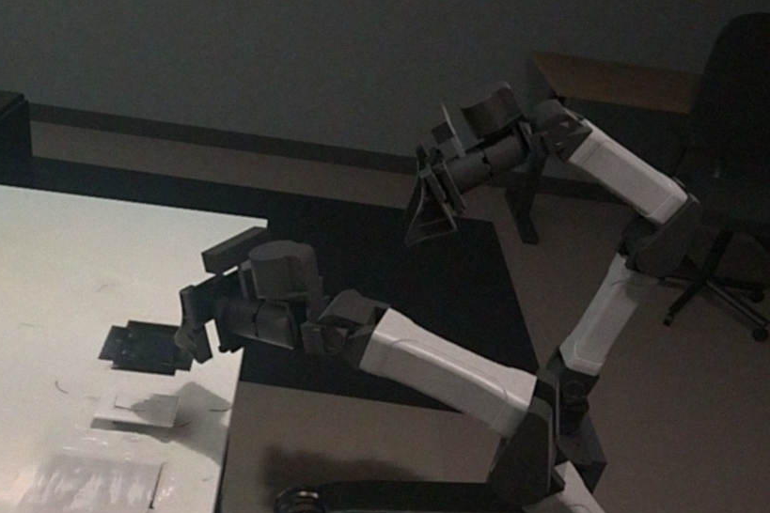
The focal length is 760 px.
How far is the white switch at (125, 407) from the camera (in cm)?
107.2
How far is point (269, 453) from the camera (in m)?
2.20
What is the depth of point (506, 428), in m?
0.81
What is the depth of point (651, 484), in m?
2.27
